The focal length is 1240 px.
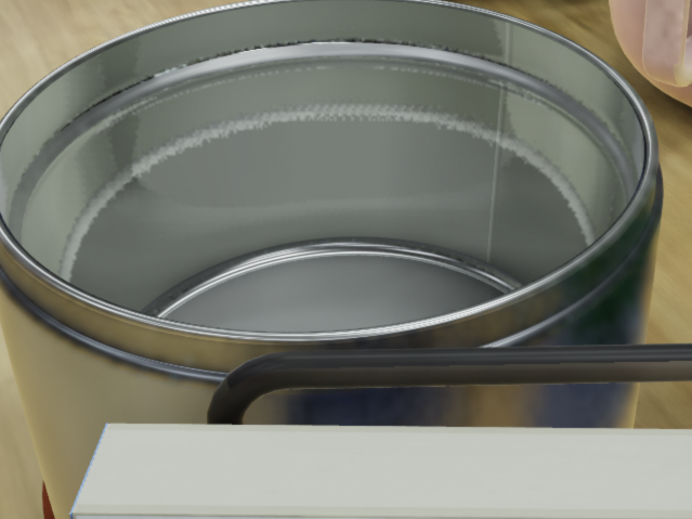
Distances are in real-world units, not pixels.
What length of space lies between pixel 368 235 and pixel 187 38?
0.063 meters

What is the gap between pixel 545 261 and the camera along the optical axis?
0.850ft

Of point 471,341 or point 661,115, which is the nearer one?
point 471,341

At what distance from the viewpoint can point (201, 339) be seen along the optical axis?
0.169 metres

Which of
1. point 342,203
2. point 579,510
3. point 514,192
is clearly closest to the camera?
point 579,510

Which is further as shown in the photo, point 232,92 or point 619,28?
point 619,28

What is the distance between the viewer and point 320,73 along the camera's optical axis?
0.867 feet

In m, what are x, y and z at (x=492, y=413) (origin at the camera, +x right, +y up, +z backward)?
(0.021, -0.022, -0.179)

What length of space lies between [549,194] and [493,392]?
84 millimetres

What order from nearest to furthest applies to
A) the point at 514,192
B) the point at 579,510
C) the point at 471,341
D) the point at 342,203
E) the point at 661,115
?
the point at 579,510 → the point at 471,341 → the point at 514,192 → the point at 342,203 → the point at 661,115

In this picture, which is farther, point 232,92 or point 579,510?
point 232,92

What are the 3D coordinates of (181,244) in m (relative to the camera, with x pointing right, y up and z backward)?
(-0.035, 0.003, -0.271)

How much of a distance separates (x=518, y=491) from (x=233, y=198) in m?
0.166

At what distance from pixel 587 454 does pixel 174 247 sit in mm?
162

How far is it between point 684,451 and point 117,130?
156 millimetres

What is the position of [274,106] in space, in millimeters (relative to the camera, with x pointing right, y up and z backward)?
(-15, 33, -267)

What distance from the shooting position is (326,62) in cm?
26.3

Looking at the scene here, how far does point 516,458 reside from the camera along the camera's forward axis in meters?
0.121

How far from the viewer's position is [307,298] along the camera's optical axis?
10.70 inches

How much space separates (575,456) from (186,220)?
0.161m

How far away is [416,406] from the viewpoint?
0.173m

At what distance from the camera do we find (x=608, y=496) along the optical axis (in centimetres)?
11.6

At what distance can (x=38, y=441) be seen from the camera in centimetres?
21.2
